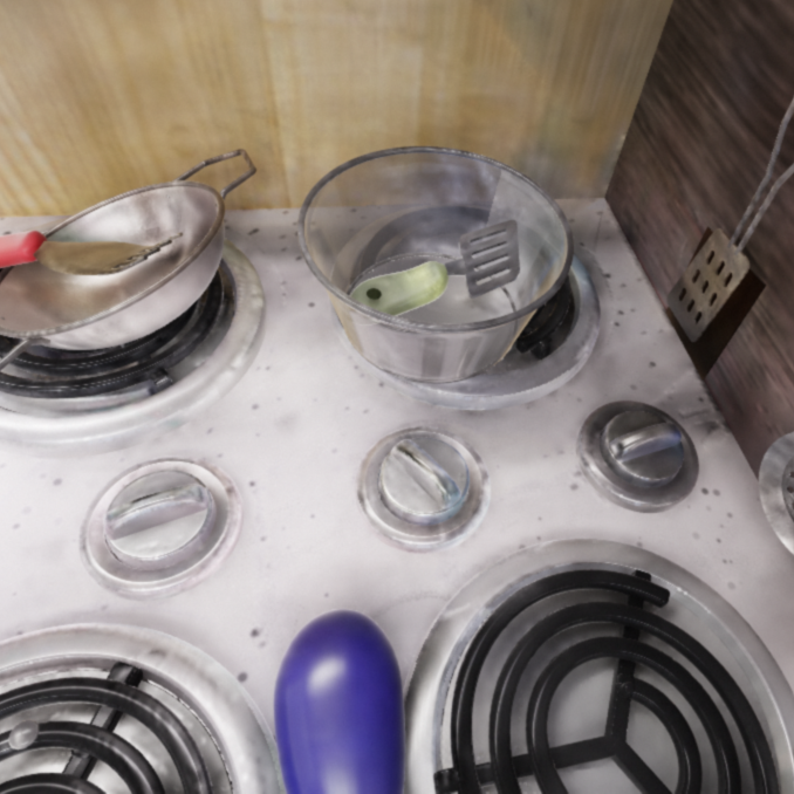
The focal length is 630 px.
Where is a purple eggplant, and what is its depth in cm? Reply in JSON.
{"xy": [344, 711], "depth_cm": 16.6}
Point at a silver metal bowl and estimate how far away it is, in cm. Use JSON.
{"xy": [163, 279], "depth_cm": 21.2}
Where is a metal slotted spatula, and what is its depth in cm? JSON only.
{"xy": [730, 259], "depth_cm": 25.6}
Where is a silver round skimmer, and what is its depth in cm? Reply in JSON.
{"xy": [793, 529], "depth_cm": 23.3}
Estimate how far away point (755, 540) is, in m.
0.256
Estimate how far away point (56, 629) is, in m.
0.193
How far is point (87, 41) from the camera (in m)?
0.256
